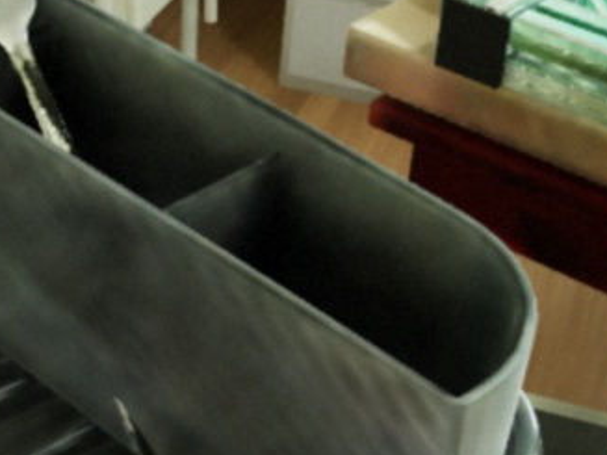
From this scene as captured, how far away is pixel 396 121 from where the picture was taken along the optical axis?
0.87 metres

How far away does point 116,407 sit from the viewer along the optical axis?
440mm

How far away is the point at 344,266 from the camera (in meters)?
0.40

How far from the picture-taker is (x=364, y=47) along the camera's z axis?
855 mm

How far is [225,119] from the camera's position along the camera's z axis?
0.42 m

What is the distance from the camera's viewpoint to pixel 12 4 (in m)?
0.46

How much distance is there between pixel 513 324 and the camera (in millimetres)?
350

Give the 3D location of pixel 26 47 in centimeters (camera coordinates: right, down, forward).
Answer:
(-7.8, -5.1, 45.1)

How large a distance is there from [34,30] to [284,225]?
0.339ft

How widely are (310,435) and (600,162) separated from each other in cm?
45.7

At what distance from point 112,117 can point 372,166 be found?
0.10 m

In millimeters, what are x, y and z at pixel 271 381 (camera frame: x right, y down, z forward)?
(-7, 36, 365)

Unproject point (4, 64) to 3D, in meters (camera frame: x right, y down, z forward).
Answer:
(-0.085, -0.047, 0.456)

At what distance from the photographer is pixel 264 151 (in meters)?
0.41

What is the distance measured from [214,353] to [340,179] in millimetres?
54

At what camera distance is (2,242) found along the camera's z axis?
443mm
